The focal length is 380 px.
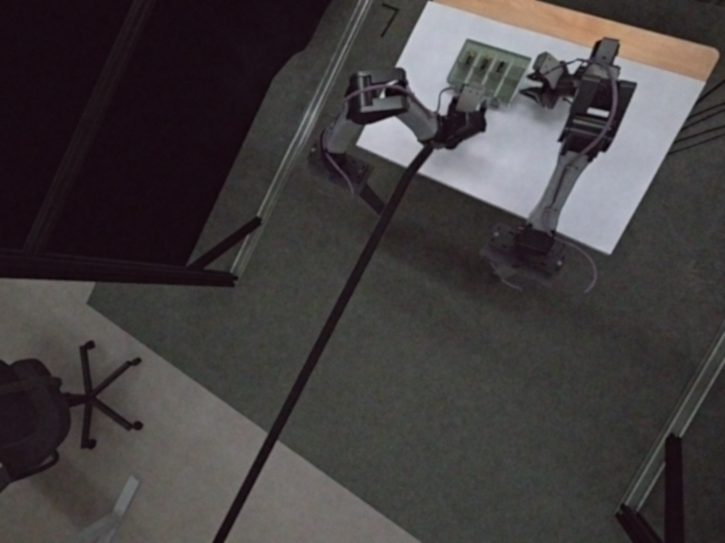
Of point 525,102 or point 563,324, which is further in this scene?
point 563,324

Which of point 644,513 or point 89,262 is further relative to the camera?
point 644,513

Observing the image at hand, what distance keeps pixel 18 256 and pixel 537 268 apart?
1.422m

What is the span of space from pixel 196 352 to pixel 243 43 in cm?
160.9

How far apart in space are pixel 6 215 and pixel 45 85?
1.381 ft

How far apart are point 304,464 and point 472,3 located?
6.771ft

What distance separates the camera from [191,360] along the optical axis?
2156 mm

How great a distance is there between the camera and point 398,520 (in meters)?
1.794

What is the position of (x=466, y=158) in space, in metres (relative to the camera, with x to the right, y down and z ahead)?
(0.310, -0.337, 1.133)

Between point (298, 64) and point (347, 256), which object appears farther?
point (298, 64)

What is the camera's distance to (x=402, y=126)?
1.191 metres

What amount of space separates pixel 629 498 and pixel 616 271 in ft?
2.985

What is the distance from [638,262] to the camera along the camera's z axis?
1599 mm

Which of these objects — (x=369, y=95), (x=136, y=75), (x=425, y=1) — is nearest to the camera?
(x=369, y=95)

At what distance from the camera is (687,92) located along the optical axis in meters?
0.995

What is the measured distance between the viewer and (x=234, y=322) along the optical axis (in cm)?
209.7

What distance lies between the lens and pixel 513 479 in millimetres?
1674

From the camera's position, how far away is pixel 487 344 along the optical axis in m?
1.738

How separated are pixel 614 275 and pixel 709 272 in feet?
1.105

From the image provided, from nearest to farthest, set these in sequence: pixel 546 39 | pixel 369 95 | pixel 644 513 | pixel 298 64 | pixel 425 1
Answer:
pixel 369 95
pixel 546 39
pixel 644 513
pixel 425 1
pixel 298 64

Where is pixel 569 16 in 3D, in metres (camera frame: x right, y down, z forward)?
(0.599, -0.738, 1.104)

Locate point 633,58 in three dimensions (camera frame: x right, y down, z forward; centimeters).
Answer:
(74.7, -58.9, 105.3)

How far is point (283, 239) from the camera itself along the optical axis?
80.67 inches
